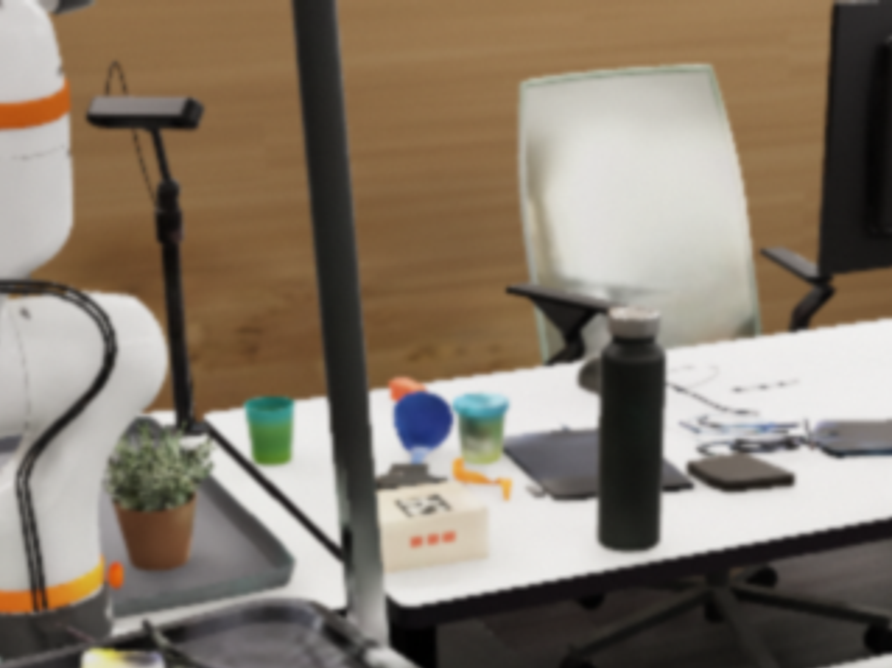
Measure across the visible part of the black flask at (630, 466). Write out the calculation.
Physical size ≈ 24.2 cm
Edges: (629, 552), (633, 338)
Size in pixels = sqrt((633 - 629)^2 + (552 - 338)^2) = 214 px
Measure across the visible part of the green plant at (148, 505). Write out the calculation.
Physical size ≈ 15.7 cm
Edges: (133, 564), (169, 430)
Size in pixels = sqrt((169 - 133)^2 + (564 - 430)^2) = 139 px
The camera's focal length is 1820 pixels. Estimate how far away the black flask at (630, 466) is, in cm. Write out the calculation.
Distance = focal length * physical size / size in pixels = 1820 * 24.2 / 214 = 205.8 cm
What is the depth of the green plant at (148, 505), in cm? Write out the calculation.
Distance = focal length * physical size / size in pixels = 1820 * 15.7 / 139 = 205.6 cm
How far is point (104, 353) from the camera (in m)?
1.41
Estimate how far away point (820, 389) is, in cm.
260.8
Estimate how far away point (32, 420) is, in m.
1.45
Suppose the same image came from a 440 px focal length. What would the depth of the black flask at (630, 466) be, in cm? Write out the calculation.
Distance = focal length * physical size / size in pixels = 440 * 24.2 / 214 = 49.8 cm
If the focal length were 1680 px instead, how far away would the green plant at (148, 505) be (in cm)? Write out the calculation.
Distance = focal length * physical size / size in pixels = 1680 * 15.7 / 139 = 189.8 cm
